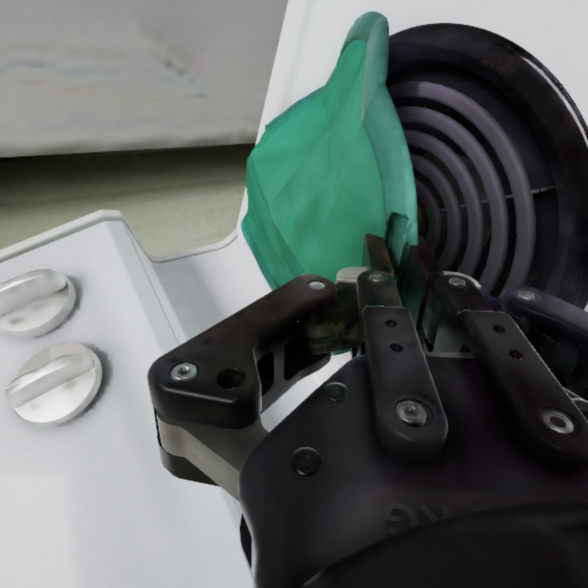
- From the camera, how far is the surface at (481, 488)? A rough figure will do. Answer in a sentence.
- Looking through the camera, the surface at (481, 488) is about 7cm away.
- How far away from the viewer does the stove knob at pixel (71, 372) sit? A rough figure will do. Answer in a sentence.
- Looking through the camera, the stove knob at pixel (71, 372) is about 24cm away.
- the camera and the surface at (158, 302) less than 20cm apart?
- no
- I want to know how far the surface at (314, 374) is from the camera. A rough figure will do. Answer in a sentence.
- Along the camera's viewing axis, the surface at (314, 374) is 34cm out.
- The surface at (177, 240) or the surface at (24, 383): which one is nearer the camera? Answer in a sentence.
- Between the surface at (177, 240) and the surface at (24, 383), the one closer to the camera is the surface at (24, 383).
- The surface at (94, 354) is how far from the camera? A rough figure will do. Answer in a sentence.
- The surface at (94, 354) is at a depth of 25cm.
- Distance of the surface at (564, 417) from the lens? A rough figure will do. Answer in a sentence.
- In camera coordinates, the surface at (564, 417) has a depth of 7cm.
